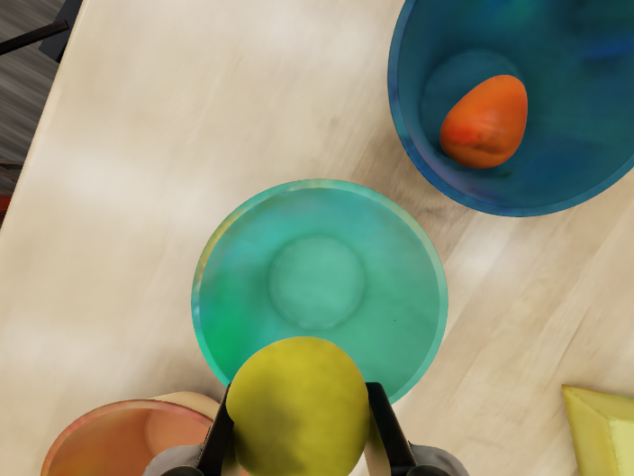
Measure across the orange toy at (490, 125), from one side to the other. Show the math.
Actual size ≈ 3.6 cm
Edge pixels: (462, 97), (515, 150)
Size in the image = √((515 − 462)² + (150 − 97)²) = 75 px
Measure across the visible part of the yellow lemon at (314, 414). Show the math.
Actual size ≈ 3.9 cm
Edge pixels: (234, 430), (369, 404)
Size in the image = √((369 − 234)² + (430 − 404)²) = 137 px
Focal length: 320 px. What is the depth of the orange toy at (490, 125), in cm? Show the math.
Depth = focal length × actual size ÷ size in the image = 320 × 3.6 ÷ 75 = 15.4 cm
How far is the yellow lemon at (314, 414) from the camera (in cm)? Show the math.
Depth = focal length × actual size ÷ size in the image = 320 × 3.9 ÷ 137 = 9.1 cm
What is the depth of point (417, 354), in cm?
16.0
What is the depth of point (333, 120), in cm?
19.2
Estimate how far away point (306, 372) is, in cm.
9.0
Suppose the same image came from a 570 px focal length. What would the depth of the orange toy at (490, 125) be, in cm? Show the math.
Depth = focal length × actual size ÷ size in the image = 570 × 3.6 ÷ 75 = 27.4 cm
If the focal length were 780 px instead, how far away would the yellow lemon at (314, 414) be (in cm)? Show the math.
Depth = focal length × actual size ÷ size in the image = 780 × 3.9 ÷ 137 = 22.2 cm
